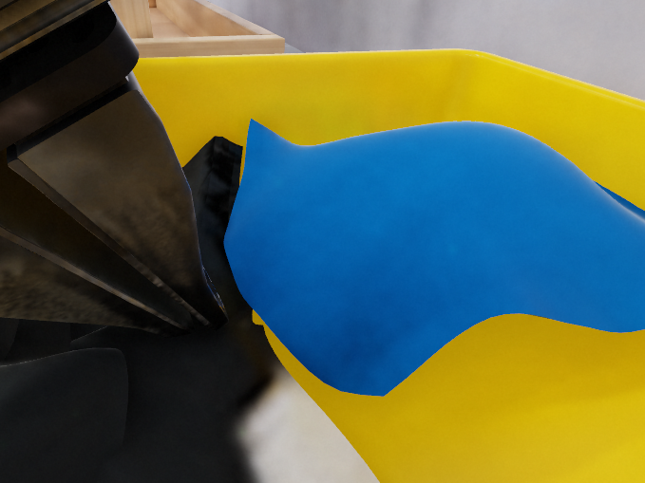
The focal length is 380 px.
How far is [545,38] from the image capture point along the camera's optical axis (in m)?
0.257

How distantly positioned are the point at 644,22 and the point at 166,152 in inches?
10.46

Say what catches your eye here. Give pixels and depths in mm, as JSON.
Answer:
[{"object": "blue cloth", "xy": [369, 299], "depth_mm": 107}]

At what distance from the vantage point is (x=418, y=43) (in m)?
0.349

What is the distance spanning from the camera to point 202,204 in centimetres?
15.9

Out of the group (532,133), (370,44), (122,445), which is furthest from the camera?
(370,44)

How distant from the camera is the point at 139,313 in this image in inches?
3.43

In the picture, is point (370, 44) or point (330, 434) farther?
point (370, 44)

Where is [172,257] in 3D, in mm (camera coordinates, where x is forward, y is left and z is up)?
(77, 32, -3)

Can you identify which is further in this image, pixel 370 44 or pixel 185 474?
pixel 370 44

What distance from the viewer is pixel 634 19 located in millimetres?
218

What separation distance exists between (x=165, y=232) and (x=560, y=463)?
11.7 centimetres

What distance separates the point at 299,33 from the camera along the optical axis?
1.745 ft

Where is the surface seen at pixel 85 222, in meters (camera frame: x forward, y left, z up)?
(0.059, 0.040, 0.003)

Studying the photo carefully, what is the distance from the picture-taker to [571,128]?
19.6cm

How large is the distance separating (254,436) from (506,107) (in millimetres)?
216

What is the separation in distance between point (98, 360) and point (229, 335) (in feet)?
0.120

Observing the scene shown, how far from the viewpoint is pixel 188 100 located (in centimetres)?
18.1
